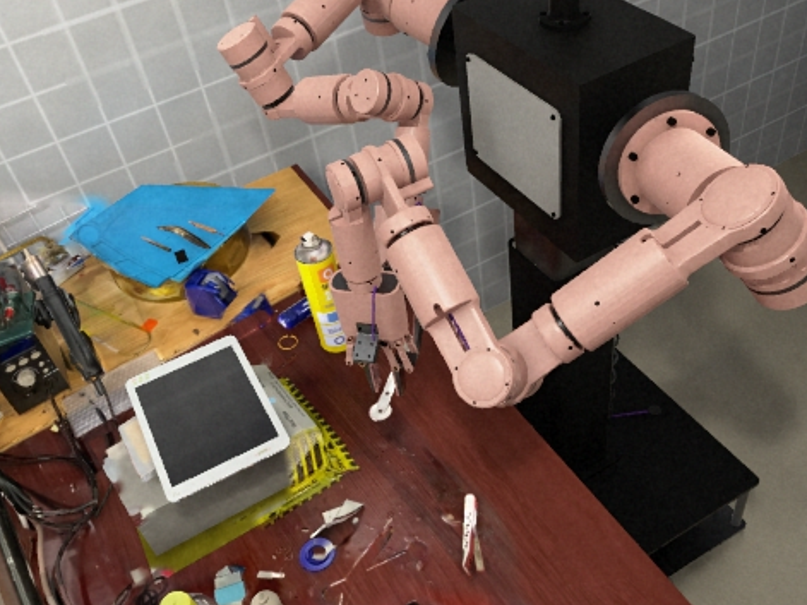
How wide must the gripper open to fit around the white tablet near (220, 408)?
Roughly 0.18m.
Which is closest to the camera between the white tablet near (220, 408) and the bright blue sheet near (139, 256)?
The white tablet.
